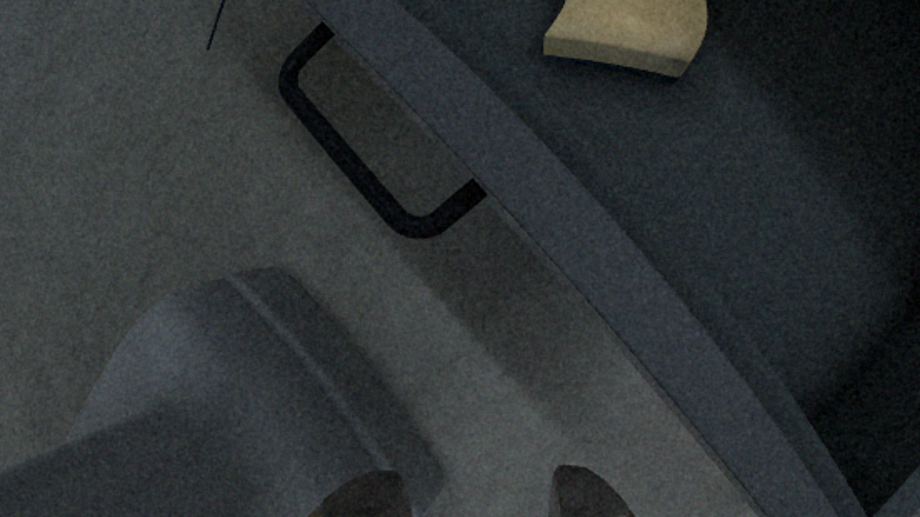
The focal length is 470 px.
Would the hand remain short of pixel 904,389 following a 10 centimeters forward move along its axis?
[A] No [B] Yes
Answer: [A]
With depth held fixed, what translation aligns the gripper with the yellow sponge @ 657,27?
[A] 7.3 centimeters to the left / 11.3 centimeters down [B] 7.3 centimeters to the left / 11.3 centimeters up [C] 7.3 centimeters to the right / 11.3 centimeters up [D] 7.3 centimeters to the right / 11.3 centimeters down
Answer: [C]
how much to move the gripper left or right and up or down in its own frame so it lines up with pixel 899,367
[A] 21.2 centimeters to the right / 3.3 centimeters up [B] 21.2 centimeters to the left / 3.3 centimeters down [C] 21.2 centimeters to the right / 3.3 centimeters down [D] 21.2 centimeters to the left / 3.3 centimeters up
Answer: [C]
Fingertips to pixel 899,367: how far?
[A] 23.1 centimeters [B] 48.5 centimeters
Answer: [A]
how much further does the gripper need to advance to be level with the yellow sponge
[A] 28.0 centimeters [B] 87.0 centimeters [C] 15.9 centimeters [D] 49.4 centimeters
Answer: [C]
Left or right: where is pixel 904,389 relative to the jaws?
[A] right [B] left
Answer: [A]
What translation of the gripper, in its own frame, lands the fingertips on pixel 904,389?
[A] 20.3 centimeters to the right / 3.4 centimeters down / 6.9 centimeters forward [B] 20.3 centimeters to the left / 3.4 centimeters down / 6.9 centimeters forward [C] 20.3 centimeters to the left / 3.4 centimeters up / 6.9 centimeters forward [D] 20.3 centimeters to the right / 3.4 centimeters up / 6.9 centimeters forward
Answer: [A]
